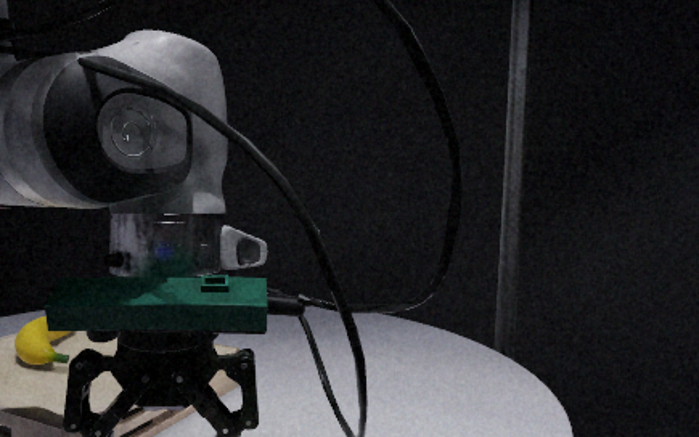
- Identify the one closer to the camera: the yellow banana at column 34, row 351 or the surface at column 629, row 12.
- the yellow banana at column 34, row 351
- Now find how far the surface at column 677, row 428 is from the yellow banana at column 34, row 351. Report lengths in m.
- approximately 1.32 m
- Estimate the distance that separates the surface at column 629, row 195 and the surface at column 629, row 12. Report lengths in m.
- approximately 0.41 m
- Is the separation between the surface at column 629, row 195 and the camera under 0.8 m?
- no
- Please give distance of the surface at column 391, row 121 from the surface at column 89, row 272. Report lengths in m.
- approximately 0.93 m
- What is the depth value of the surface at column 391, row 121? Report lengths in m.
- approximately 1.29 m
